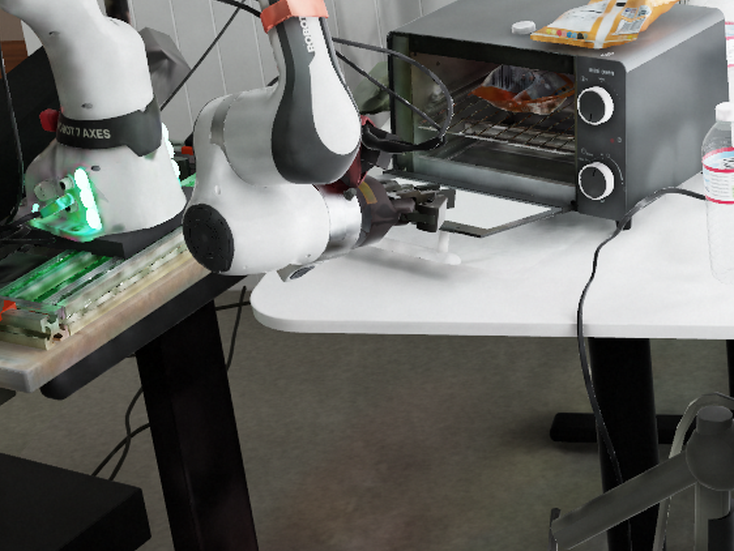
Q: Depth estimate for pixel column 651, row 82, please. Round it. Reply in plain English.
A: The range from the camera to pixel column 651, row 82 is 2.2 metres.
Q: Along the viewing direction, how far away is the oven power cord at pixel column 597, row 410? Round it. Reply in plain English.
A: The camera sees the oven power cord at pixel column 597, row 410 at a depth of 2.1 metres.
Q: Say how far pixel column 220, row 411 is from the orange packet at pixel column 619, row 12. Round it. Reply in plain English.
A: The vector from pixel column 220, row 411 to the orange packet at pixel column 619, row 12 has a length of 0.7 metres.
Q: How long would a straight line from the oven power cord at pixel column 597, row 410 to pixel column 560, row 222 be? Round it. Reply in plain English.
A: The distance from the oven power cord at pixel column 597, row 410 to pixel column 560, row 222 is 0.3 metres.
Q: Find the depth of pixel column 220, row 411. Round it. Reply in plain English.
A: Pixel column 220, row 411 has a depth from the camera of 2.5 metres.
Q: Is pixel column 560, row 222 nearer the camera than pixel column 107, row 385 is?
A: yes
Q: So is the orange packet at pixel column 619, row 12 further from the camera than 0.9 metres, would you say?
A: yes
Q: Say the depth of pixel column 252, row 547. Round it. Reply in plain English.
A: The z-distance from the camera to pixel column 252, row 547 is 2.6 metres.
